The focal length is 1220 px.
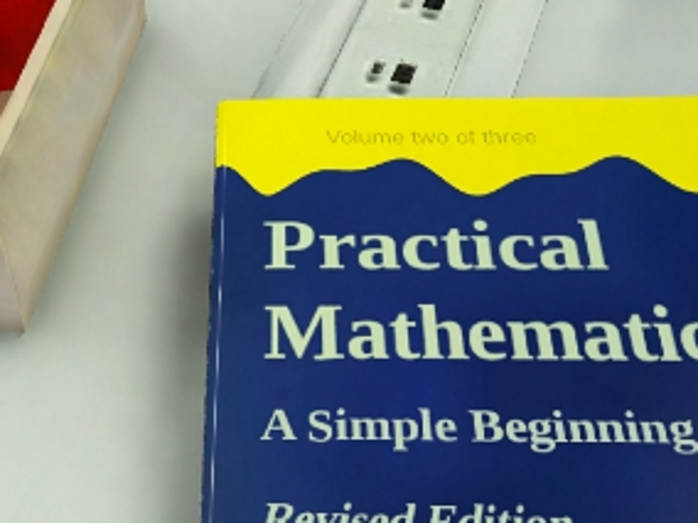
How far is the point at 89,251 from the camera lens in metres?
0.351

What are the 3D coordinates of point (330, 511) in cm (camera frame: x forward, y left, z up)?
(25.9, 0.4, -5.3)

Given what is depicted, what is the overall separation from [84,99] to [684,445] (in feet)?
0.622

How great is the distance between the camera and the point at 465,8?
42.1 cm

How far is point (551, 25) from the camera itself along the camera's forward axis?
1.374ft

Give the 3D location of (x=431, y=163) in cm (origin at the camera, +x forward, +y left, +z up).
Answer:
(32.0, -2.1, 2.6)

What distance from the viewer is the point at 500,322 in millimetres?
290

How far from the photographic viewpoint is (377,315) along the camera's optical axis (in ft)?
0.951

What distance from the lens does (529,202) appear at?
1.028 ft

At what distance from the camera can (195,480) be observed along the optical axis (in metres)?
0.309

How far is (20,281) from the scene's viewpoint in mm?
320

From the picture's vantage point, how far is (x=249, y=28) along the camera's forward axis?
412 millimetres

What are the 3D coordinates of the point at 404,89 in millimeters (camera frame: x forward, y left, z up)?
(396, -17, 55)
